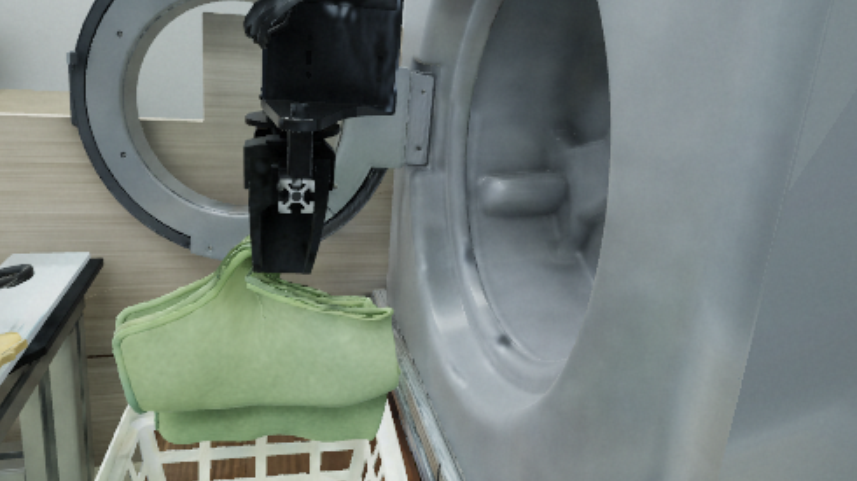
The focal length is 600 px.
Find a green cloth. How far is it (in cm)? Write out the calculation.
Pixel: (249, 362)
Endpoints: (112, 340), (393, 337)
Size in the image = sqrt((393 - 112)**2 + (340 - 337)**2) = 281 px
Real size ~ 10.3 cm
Distance = focal length * real size / size in the image = 600 * 10.3 / 281 = 22.0 cm
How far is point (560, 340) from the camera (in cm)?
35.7
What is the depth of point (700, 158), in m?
0.15
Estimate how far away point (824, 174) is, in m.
0.14
